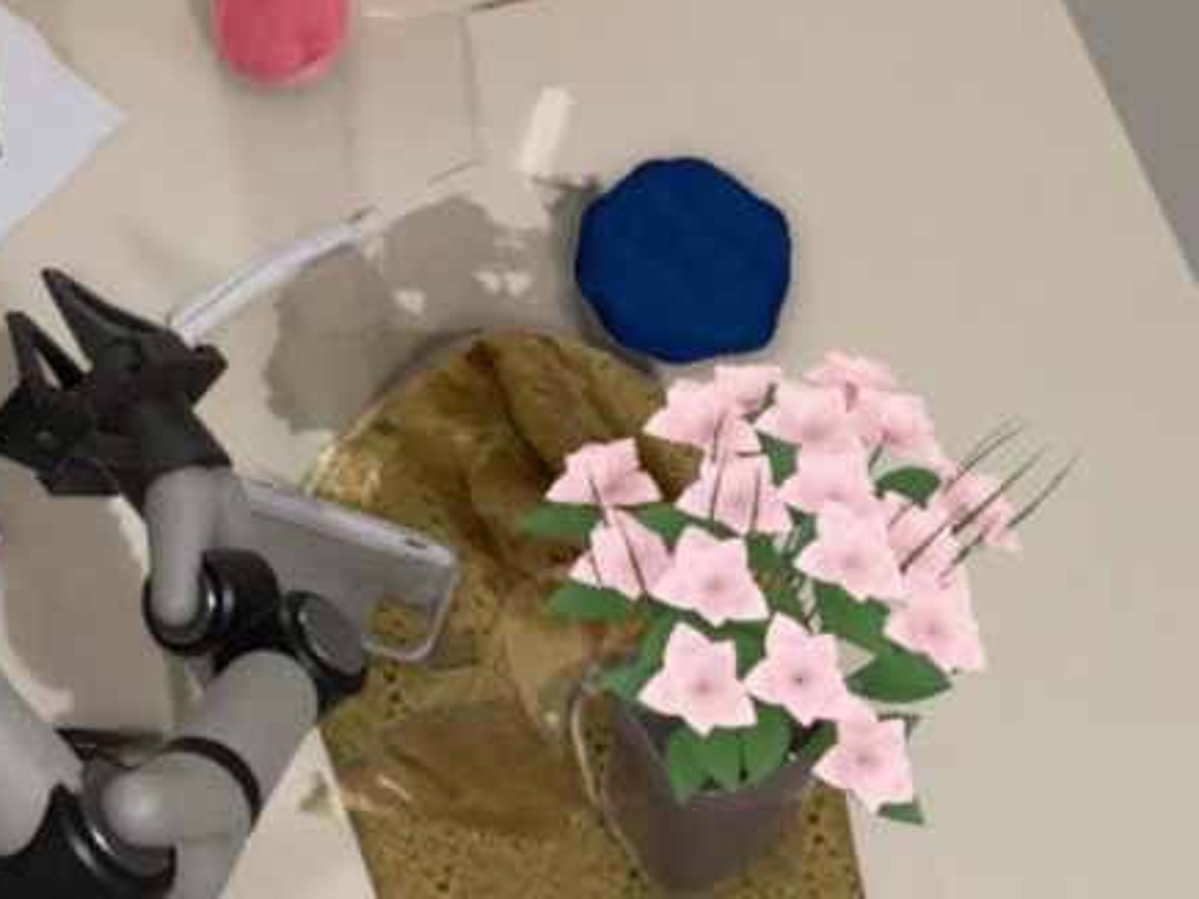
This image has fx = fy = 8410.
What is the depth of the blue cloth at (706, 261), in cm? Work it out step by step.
Real span ≈ 12.0 cm
Opposite edges: (574, 261), (790, 261)
Span in pixels = 790 - 574 = 216 px
Depth = focal length × real span / span in pixels = 8410 × 12.0 / 216 = 467.2 cm
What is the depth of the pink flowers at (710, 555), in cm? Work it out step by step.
Real span ≈ 24.0 cm
Opposite edges: (551, 490), (983, 666)
Span in pixels = √((983 - 551)² + (666 - 490)²) = 466 px
Depth = focal length × real span / span in pixels = 8410 × 24.0 / 466 = 433.1 cm
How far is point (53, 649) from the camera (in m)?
4.553
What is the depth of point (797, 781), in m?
4.401
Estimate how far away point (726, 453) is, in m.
4.157
